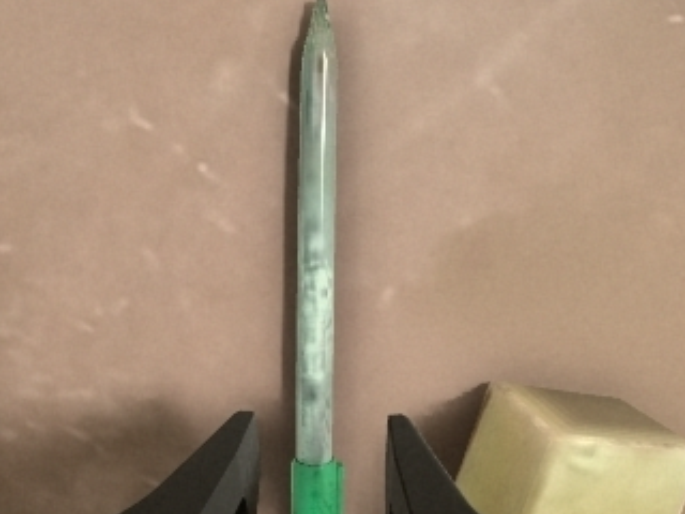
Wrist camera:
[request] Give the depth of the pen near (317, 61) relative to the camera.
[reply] 128 millimeters
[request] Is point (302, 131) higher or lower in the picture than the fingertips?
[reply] higher
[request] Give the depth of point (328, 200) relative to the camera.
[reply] 127 millimeters
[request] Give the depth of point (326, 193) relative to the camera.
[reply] 127 millimeters
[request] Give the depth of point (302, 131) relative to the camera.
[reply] 129 millimeters
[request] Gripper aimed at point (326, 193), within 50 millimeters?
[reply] yes
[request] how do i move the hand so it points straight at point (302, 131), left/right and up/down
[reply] left: 5 millimeters and up: 41 millimeters
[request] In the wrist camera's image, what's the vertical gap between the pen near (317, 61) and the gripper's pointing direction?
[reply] up: 54 millimeters
